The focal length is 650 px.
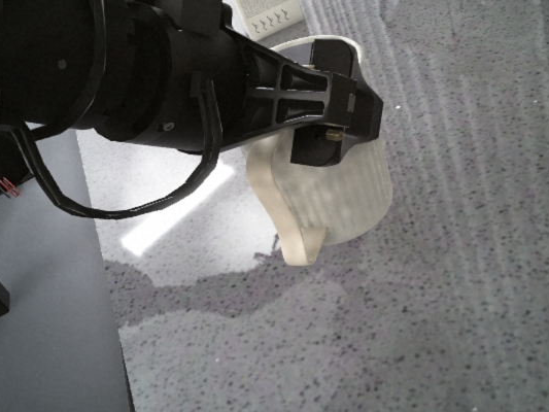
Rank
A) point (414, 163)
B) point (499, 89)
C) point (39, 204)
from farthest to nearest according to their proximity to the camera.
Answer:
1. point (39, 204)
2. point (499, 89)
3. point (414, 163)

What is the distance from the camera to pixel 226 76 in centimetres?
27.1

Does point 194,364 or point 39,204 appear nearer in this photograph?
point 194,364

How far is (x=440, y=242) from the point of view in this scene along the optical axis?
16.89 inches

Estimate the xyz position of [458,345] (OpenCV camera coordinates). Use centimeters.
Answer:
(10.3, 7.8, 36.4)

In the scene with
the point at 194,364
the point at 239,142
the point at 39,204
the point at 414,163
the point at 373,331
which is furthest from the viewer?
the point at 39,204

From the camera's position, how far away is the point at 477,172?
46.8cm

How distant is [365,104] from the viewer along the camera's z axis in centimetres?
32.5

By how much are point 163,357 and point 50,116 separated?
0.247 m

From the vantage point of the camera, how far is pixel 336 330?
0.403 meters

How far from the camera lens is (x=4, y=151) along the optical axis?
88.0 centimetres

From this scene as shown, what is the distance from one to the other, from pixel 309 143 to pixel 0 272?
570 millimetres

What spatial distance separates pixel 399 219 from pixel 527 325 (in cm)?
12.6

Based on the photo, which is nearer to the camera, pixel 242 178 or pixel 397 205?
pixel 397 205

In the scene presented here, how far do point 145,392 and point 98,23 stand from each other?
0.272m

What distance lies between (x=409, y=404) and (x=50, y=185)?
0.224 metres

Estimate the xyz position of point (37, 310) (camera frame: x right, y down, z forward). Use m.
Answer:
(-0.242, 0.107, 0.656)

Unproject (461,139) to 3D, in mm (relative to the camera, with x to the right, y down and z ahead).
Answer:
(144, -51, 504)

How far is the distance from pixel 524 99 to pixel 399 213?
0.148 metres

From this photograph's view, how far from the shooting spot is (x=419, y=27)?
2.198ft

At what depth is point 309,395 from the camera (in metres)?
0.374

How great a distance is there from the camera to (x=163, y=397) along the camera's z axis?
0.411 meters

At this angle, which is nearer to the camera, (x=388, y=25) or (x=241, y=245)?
(x=241, y=245)
